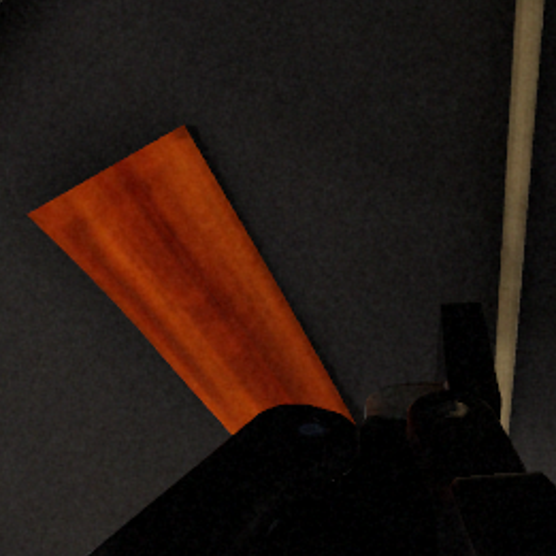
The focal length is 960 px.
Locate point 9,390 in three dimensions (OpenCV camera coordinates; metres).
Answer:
(-0.054, 0.024, 0.201)

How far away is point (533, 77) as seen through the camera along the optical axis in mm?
172

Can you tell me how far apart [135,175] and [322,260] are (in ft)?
0.149

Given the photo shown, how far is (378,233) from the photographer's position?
0.195 m

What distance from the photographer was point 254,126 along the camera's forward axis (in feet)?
0.566

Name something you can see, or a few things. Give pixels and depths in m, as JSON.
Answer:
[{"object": "orange strip", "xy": [188, 273], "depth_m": 0.183}]

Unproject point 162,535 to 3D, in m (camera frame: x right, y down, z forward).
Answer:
(-0.012, 0.026, 0.098)

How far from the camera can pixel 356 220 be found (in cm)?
19.1

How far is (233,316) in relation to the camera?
0.636 ft

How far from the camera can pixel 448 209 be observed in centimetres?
19.5

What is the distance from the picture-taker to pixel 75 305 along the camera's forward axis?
190 mm

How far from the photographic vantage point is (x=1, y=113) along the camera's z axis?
0.161 metres
